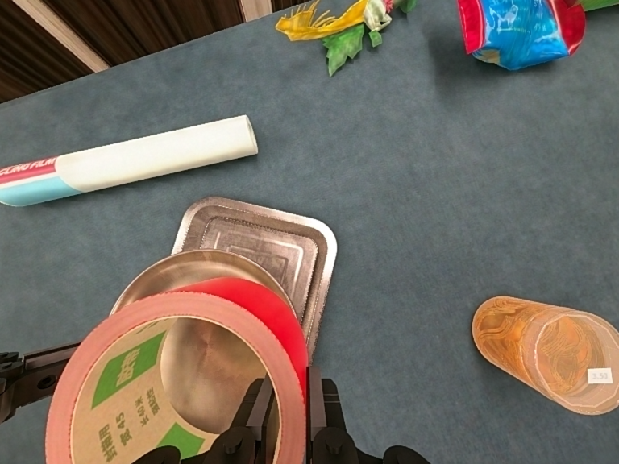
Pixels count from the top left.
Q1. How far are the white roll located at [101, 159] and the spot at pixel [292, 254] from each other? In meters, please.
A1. 0.238m.

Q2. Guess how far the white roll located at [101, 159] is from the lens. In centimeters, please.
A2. 21.8cm.

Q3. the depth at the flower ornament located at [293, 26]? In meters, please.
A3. 0.237m.

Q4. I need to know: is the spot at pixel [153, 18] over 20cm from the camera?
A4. Yes.

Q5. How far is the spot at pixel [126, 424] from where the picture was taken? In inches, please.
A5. 3.6in.

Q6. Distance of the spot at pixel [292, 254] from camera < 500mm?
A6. Yes.

